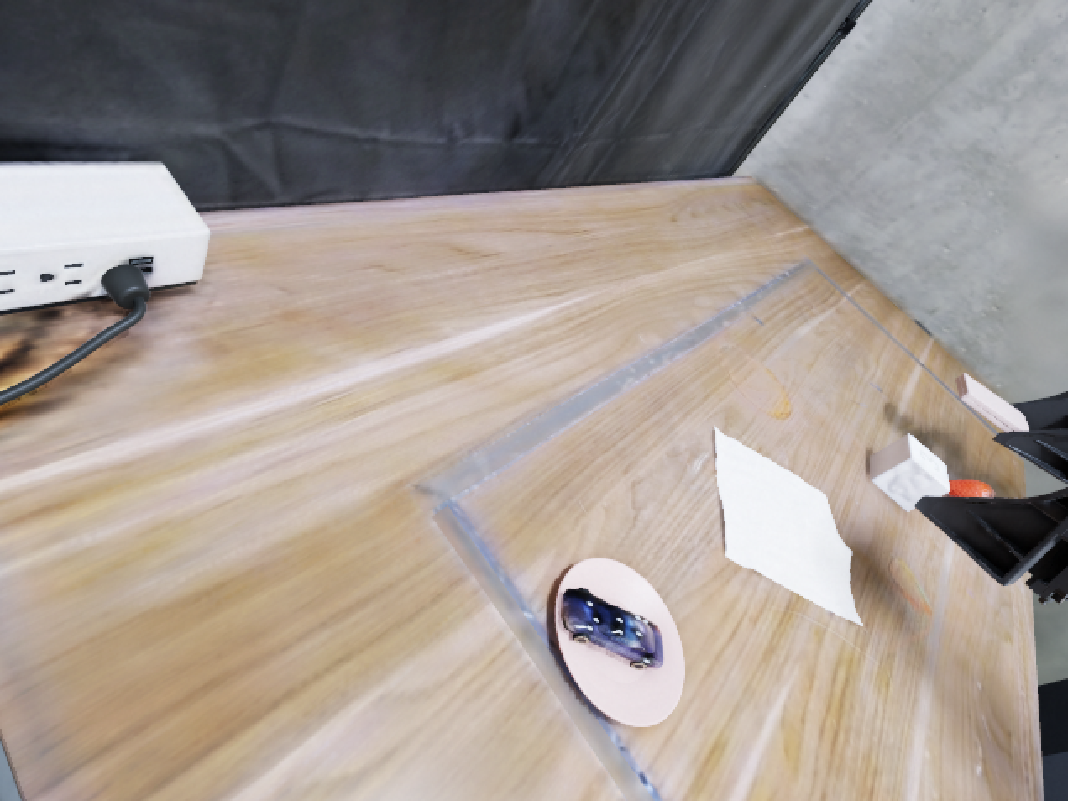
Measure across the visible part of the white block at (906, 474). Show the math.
Physical size ≈ 7.3 cm
Edges: (881, 490), (936, 457)
Apparent size = √((936 − 881)² + (490 − 457)²) = 64 px
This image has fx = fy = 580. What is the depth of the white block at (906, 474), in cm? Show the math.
Distance = focal length × physical size / apparent size = 580 × 7.3 / 64 = 66.2 cm
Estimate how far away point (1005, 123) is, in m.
1.071
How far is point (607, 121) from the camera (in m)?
0.720
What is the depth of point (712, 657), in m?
0.393
